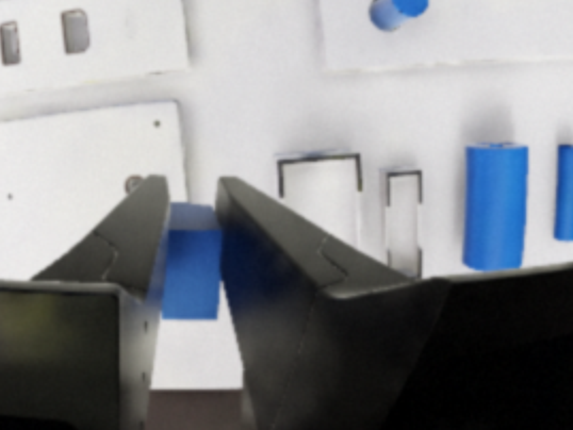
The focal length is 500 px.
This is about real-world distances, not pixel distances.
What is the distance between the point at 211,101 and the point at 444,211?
0.432 ft

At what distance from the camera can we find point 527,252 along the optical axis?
0.265m

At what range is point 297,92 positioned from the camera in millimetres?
238

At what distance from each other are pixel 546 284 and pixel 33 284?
0.044 metres

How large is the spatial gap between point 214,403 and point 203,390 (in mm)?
11

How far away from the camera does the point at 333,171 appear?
0.802 feet

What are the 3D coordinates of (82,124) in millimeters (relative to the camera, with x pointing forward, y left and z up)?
(225, 98, 44)

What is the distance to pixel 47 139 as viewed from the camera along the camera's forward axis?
0.226 meters

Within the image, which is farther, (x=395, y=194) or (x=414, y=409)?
(x=395, y=194)

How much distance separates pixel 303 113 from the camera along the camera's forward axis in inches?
9.47

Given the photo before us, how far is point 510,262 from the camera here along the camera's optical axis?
0.230 meters

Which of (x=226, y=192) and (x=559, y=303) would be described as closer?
(x=559, y=303)

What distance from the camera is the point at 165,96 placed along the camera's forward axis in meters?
0.234

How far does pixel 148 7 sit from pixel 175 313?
16.8 centimetres

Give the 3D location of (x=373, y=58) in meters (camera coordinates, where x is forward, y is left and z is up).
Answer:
(0.223, -0.043, 0.070)

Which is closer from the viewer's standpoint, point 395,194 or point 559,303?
point 559,303

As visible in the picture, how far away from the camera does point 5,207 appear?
0.232 metres

